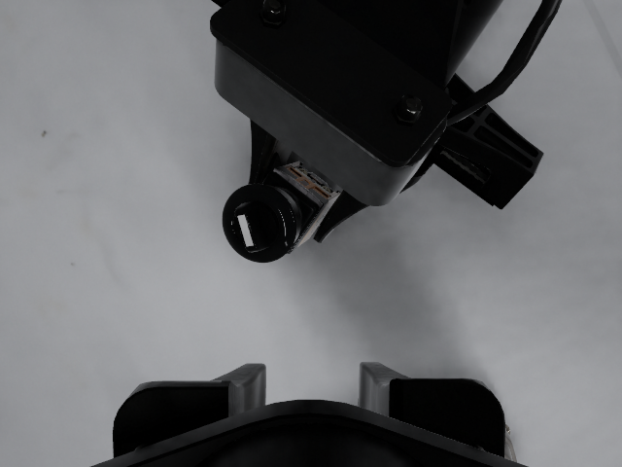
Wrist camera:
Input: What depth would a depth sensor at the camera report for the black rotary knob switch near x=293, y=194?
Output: ~25.3 centimetres.
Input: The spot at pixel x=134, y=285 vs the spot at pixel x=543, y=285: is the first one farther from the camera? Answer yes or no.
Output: Yes.
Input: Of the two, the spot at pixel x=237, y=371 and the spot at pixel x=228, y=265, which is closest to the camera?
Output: The spot at pixel x=237, y=371.
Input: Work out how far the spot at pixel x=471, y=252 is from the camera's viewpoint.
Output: ~28.5 centimetres.
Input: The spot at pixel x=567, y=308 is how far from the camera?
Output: ~27.9 centimetres.
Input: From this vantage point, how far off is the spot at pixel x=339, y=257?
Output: ~29.9 centimetres.
